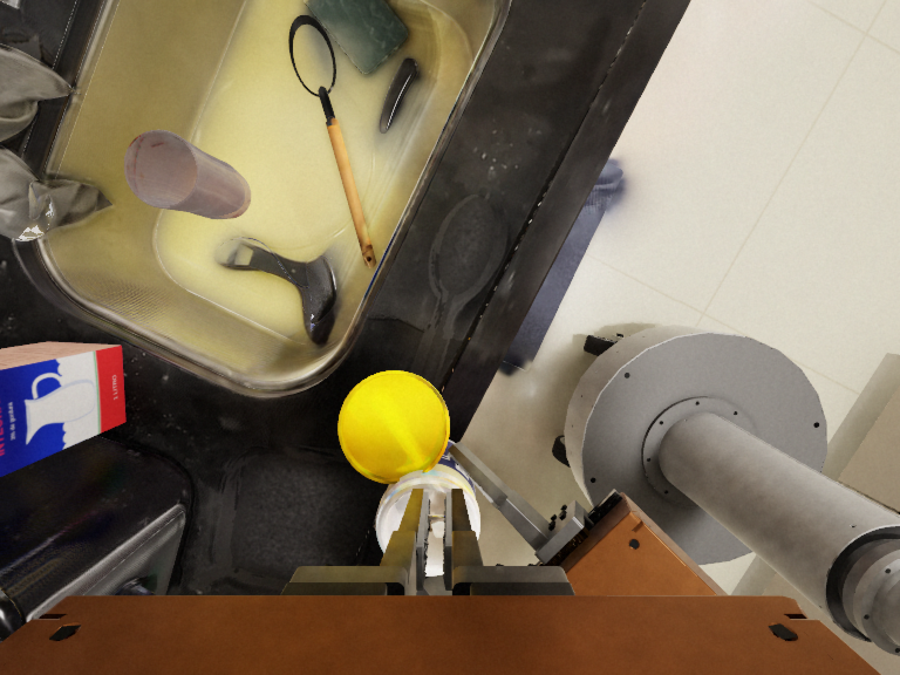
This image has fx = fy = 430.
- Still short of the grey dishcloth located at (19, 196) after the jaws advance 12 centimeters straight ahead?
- Yes.
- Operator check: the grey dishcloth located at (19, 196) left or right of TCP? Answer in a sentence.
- From the hand's current position, the grey dishcloth located at (19, 196) is to the left.
